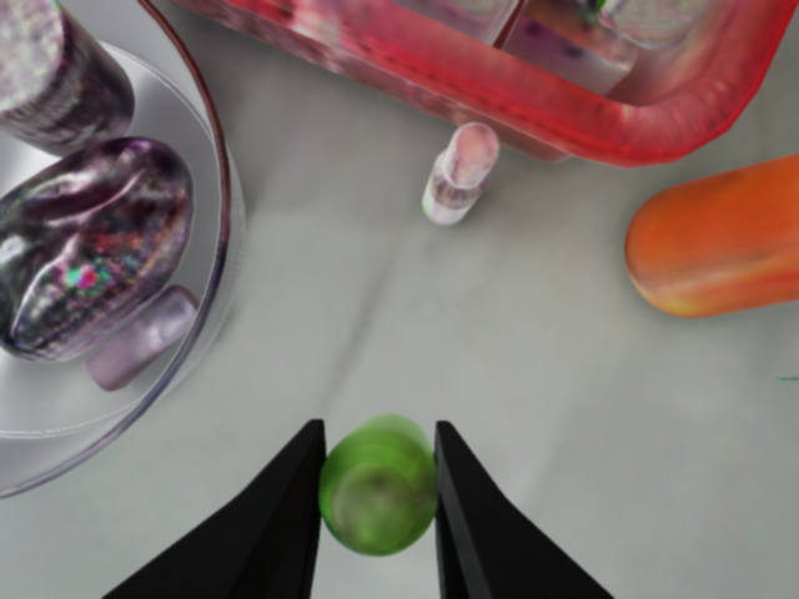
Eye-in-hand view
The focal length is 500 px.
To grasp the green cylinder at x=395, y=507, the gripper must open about 2.4 centimeters.
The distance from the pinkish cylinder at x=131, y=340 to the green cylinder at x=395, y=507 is 14.9 centimeters.
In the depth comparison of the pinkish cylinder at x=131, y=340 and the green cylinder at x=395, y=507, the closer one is the green cylinder.
